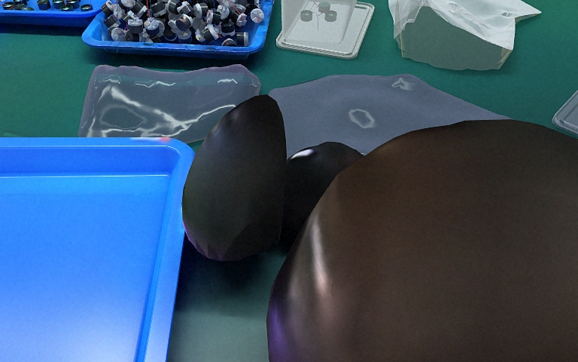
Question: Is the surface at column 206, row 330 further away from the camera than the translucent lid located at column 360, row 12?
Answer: No.

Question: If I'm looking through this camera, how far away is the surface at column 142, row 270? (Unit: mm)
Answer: 456 millimetres.

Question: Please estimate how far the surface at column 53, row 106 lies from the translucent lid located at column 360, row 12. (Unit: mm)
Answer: 506 millimetres.

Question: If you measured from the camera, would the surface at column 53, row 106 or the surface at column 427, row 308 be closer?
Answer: The surface at column 427, row 308.

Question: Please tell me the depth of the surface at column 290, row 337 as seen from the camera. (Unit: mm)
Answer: 295 millimetres.

